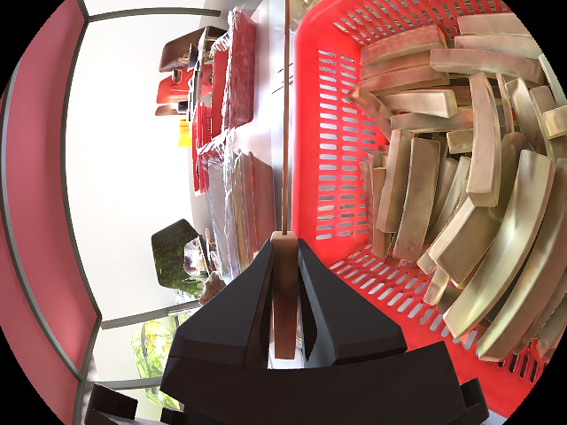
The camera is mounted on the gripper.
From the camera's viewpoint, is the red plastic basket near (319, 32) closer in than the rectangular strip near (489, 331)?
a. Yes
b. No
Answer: b
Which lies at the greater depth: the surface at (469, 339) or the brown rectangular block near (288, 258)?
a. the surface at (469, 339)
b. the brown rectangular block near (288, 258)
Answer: a
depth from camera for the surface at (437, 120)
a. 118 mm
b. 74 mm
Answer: a
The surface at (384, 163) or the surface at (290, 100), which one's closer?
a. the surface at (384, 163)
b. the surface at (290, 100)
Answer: a
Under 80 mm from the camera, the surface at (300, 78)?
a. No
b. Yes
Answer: a
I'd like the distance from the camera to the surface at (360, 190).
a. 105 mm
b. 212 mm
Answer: b
